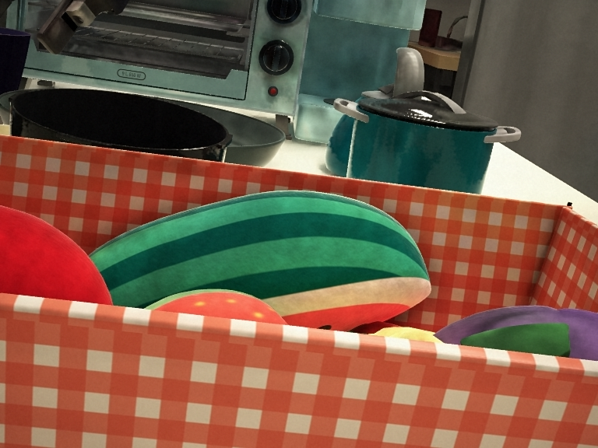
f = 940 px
Can you tell how far the dark pot lid near x=430, y=110 is from the camera?
a: 36.0 centimetres
b: 72.0 centimetres
c: 9.0 centimetres
d: 18.0 centimetres
=> b
how much deeper in the frame is the spot at pixel x=140, y=188 than the spot at pixel x=583, y=442
a: 14.8 centimetres
b: 7.5 centimetres
=> a
How far from the camera would you say the spot at pixel x=439, y=286 is?
a: 18.5 centimetres
b: 37.0 centimetres
=> b
Which is farther away in this picture, the spot at pixel x=170, y=82 or the spot at pixel x=163, y=337?
a: the spot at pixel x=170, y=82
b: the spot at pixel x=163, y=337
=> a
Estimate the depth separation of the spot at pixel x=308, y=211 relative to the spot at pixel x=98, y=442.
a: 2.6 centimetres
b: 25.9 centimetres
c: 5.6 centimetres
d: 12.0 centimetres
=> d
